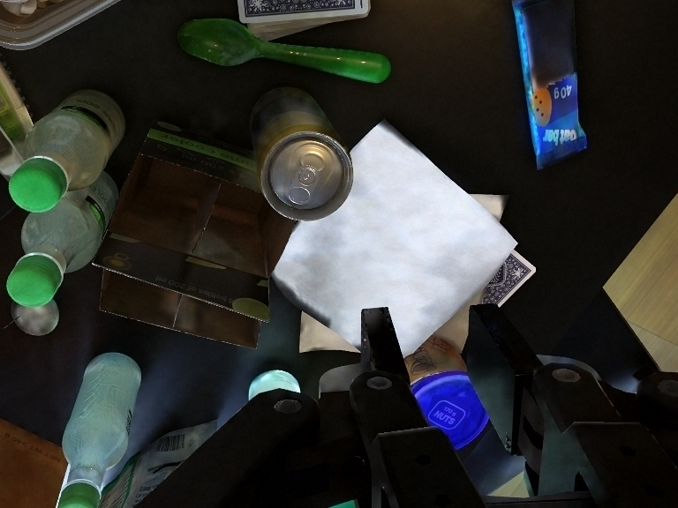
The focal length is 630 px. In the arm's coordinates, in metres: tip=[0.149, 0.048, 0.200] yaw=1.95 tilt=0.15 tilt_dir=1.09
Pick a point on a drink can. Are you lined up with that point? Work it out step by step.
Drink can: at (308, 153)
Spot straight below the gripper: (319, 142)
Error right in the picture ≈ -0.007 m
Error up in the picture ≈ -0.006 m
Picture right, in the arm's axes = (cos(yaw), sin(yaw)) = (cos(1.95), sin(1.95)) = (-0.370, 0.929)
Picture up, in the arm's axes = (-sin(yaw), cos(yaw)) = (-0.929, -0.370)
Move = error right * picture right + error up * picture up = -0.007 * (-0.370, 0.929) + (-0.006) * (-0.929, -0.370) = (0.008, -0.004) m
New position = tip + move = (0.149, 0.048) + (0.008, -0.004) = (0.157, 0.044) m
Distance to move = sqrt(0.008^2 + (-0.004)^2) = 0.009 m
Lined up (within 0.02 m)? 0.009 < 0.02, so yes
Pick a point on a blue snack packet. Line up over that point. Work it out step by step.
Blue snack packet: at (548, 124)
Spot straight below the gripper: (319, 142)
Error right in the picture ≈ 0.203 m
Error up in the picture ≈ -0.030 m (measured in the arm's xy plane; from this camera angle, the point appears above the landing spot)
Picture right, in the arm's axes = (cos(yaw), sin(yaw)) = (cos(1.95), sin(1.95)) = (-0.370, 0.929)
Picture up, in the arm's axes = (-sin(yaw), cos(yaw)) = (-0.929, -0.370)
Move = error right * picture right + error up * picture up = 0.203 * (-0.370, 0.929) + (-0.030) * (-0.929, -0.370) = (-0.047, 0.200) m
New position = tip + move = (0.149, 0.048) + (-0.047, 0.200) = (0.102, 0.248) m
Distance to move = sqrt((-0.047)^2 + 0.200^2) = 0.205 m
Lined up already (within 0.02 m)? 0.205 >= 0.02, so no
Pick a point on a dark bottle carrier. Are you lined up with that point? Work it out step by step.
Dark bottle carrier: at (157, 248)
Spot straight below the gripper: (319, 142)
Error right in the picture ≈ -0.103 m
Error up in the picture ≈ -0.069 m
Picture right, in the arm's axes = (cos(yaw), sin(yaw)) = (cos(1.95), sin(1.95)) = (-0.370, 0.929)
Picture up, in the arm's axes = (-sin(yaw), cos(yaw)) = (-0.929, -0.370)
Move = error right * picture right + error up * picture up = -0.103 * (-0.370, 0.929) + (-0.069) * (-0.929, -0.370) = (0.102, -0.070) m
New position = tip + move = (0.149, 0.048) + (0.102, -0.070) = (0.251, -0.022) m
Distance to move = sqrt(0.102^2 + (-0.070)^2) = 0.124 m
Lined up (within 0.02 m)? 0.124 >= 0.02, so no
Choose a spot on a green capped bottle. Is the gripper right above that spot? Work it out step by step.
Green capped bottle: at (91, 445)
Spot straight below the gripper: (319, 142)
Error right in the picture ≈ -0.172 m
Error up in the picture ≈ -0.225 m
Picture right, in the arm's axes = (cos(yaw), sin(yaw)) = (cos(1.95), sin(1.95)) = (-0.370, 0.929)
Picture up, in the arm's axes = (-sin(yaw), cos(yaw)) = (-0.929, -0.370)
Move = error right * picture right + error up * picture up = -0.172 * (-0.370, 0.929) + (-0.225) * (-0.929, -0.370) = (0.273, -0.077) m
New position = tip + move = (0.149, 0.048) + (0.273, -0.077) = (0.422, -0.029) m
Distance to move = sqrt(0.273^2 + (-0.077)^2) = 0.284 m
Lined up (within 0.02 m)? 0.284 >= 0.02, so no
